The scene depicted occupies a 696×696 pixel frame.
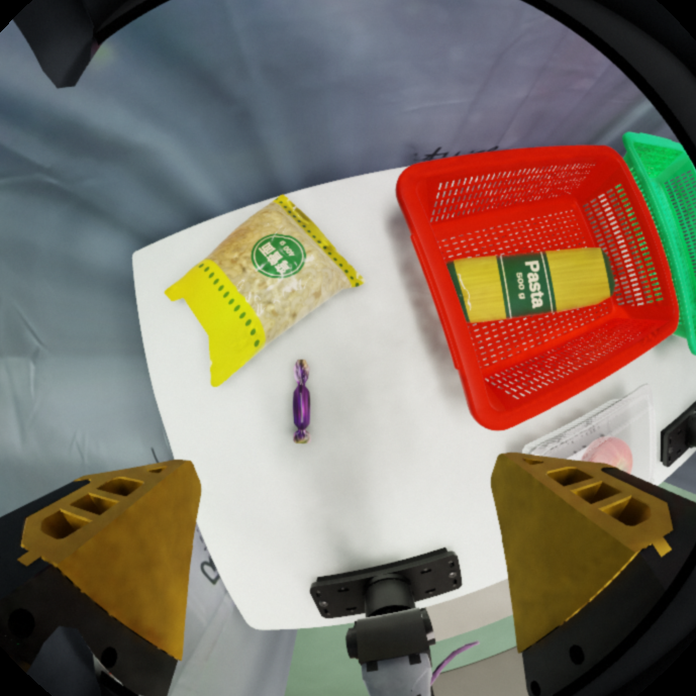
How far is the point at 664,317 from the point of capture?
0.269 meters

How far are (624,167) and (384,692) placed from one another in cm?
63.7

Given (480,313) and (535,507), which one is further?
(480,313)

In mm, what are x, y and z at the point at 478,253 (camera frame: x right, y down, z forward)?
(161, -116, 358)

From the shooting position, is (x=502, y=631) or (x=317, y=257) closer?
(x=317, y=257)

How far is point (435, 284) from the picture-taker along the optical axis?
259mm

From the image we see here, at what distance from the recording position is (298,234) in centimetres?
32.0

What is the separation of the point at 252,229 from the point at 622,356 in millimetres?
432

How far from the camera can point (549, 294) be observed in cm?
32.7

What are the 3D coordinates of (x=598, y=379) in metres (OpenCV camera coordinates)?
(0.258, 0.034, 0.256)

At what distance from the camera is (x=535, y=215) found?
35.8 cm

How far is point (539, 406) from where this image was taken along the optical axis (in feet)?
0.840

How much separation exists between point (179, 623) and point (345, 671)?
6.440ft

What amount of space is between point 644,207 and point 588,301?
0.161 m

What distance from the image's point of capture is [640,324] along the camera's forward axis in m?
0.290

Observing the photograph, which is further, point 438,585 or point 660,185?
point 660,185

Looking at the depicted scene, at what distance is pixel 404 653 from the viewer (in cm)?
19.1

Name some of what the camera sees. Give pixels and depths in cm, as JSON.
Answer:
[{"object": "purple wrapped candy", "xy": [303, 418], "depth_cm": 34.6}, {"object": "red plastic basket", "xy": [665, 313], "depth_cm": 26.9}, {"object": "yellow spaghetti package", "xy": [586, 280], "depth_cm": 32.7}]
